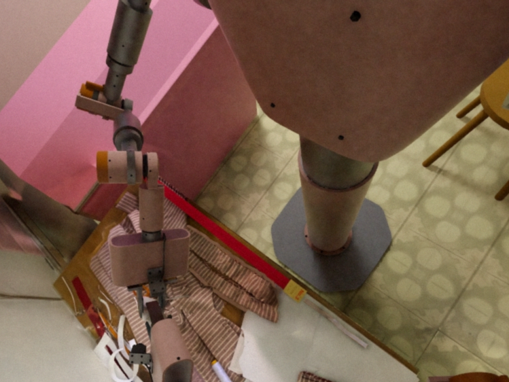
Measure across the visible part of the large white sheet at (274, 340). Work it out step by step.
Physical size: about 14.1 cm
Endpoints: (244, 333), (309, 349)
Size in the image = sqrt((309 - 244)^2 + (349 - 333)^2) = 67 px
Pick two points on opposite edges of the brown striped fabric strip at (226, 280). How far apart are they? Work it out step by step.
Physical size: about 9.9 cm
Endpoints: (218, 294), (241, 259)
Size in the image = sqrt((241 - 218)^2 + (294 - 259)^2) = 42 px
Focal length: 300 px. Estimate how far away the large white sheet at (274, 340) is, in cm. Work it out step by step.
Distance = focal length * physical size / size in the image = 300 * 14.1 / 67 = 63.1 cm
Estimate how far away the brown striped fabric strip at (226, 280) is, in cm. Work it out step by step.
Distance = focal length * physical size / size in the image = 300 * 9.9 / 42 = 70.7 cm
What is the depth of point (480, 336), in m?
1.12
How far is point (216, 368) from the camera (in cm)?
63.9
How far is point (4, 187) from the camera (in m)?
1.28
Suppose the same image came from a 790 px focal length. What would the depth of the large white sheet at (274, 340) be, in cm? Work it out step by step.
Distance = focal length * physical size / size in the image = 790 * 14.1 / 67 = 166.3 cm
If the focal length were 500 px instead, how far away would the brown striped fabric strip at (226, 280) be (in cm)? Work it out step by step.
Distance = focal length * physical size / size in the image = 500 * 9.9 / 42 = 117.9 cm
